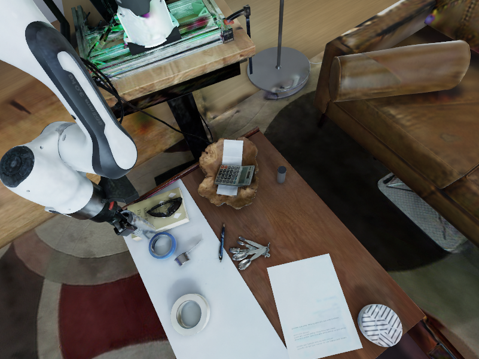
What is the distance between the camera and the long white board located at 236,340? About 71.4 centimeters
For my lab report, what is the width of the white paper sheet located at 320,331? About 21.4 centimeters
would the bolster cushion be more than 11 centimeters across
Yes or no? Yes
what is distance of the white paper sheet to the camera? About 70.5 centimeters
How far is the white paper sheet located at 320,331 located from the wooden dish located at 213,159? About 70.2 centimeters
